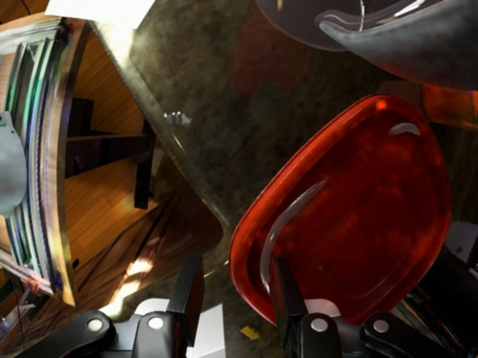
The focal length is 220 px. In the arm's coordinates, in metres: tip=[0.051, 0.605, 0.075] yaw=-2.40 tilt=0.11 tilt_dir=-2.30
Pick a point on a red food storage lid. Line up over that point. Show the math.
Red food storage lid: at (368, 168)
Going straight down, the gripper lands at: (227, 206)
Error right in the picture ~ 0.069 m
Error up in the picture ~ 0.048 m
Picture right, in the arm's axes = (cos(yaw), sin(yaw)) = (cos(-2.40), sin(-2.40)) = (-0.737, -0.675)
Picture up, in the arm's axes = (-sin(yaw), cos(yaw)) = (0.675, -0.737)
Move = error right * picture right + error up * picture up = 0.069 * (-0.737, -0.675) + 0.048 * (0.675, -0.737) = (-0.018, -0.082) m
Goal = tip + move = (0.051, 0.605) + (-0.018, -0.082) = (0.033, 0.523) m
Length of the move = sqrt((-0.018)**2 + (-0.082)**2) = 0.084 m
Already lined up (within 0.02 m)? 0.084 >= 0.02, so no
